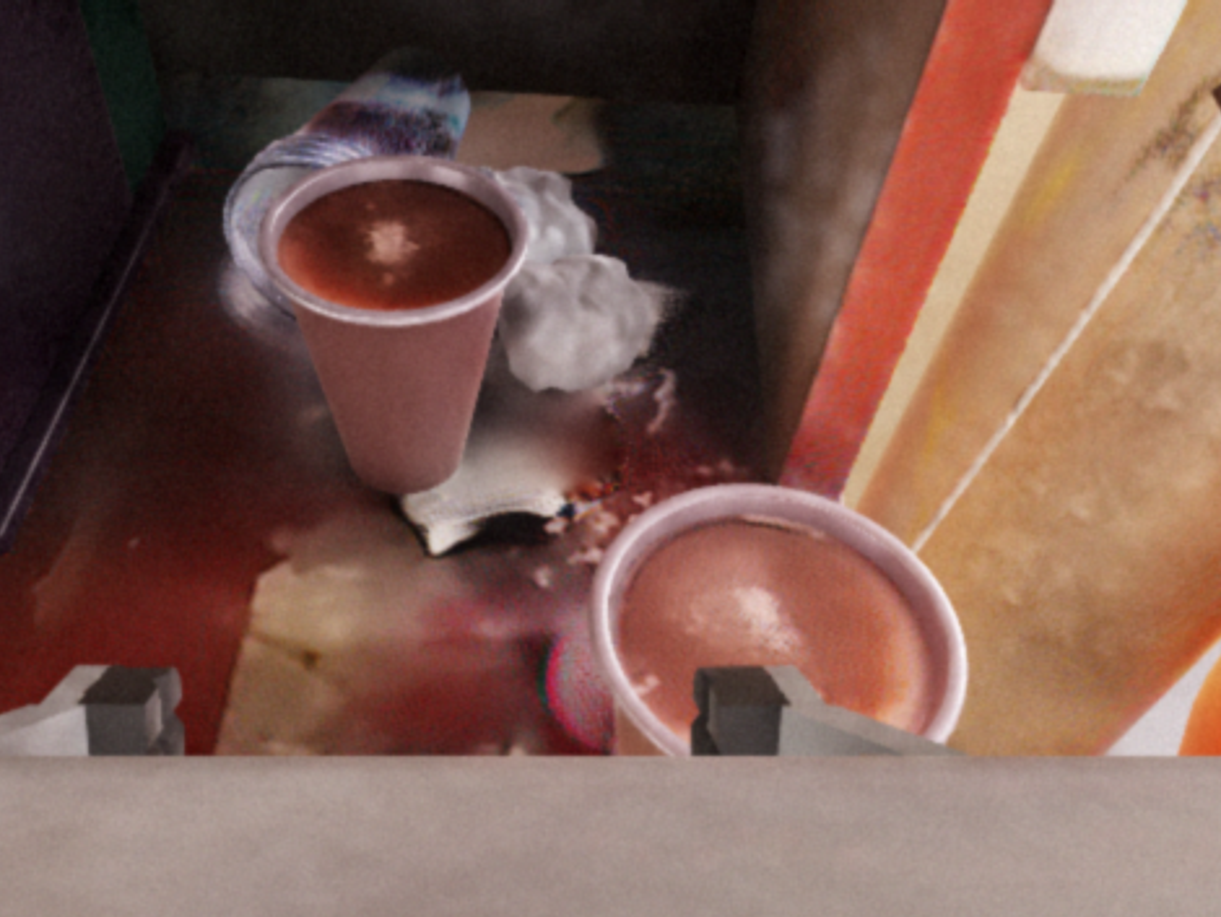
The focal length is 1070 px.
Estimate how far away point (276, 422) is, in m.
0.470
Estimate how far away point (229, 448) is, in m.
0.460
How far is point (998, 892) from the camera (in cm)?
8.7
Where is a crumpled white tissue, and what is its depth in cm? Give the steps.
Pixel: (575, 300)
Opposite edges: (570, 257), (576, 389)
Apparent size = sqrt((576 - 570)^2 + (389 - 257)^2) = 132 px
Real size: about 6.1 cm
Depth = focal length * real size / apparent size = 1070 * 6.1 / 132 = 49.4 cm
